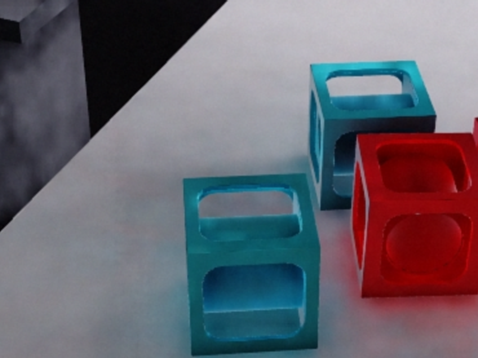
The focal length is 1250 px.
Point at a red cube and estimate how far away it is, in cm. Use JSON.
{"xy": [442, 229], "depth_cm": 48.3}
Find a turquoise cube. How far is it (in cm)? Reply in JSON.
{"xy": [220, 264], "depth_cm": 41.8}
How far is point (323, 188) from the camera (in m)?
0.505
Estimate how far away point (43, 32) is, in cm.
75.5
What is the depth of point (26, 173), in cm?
77.5
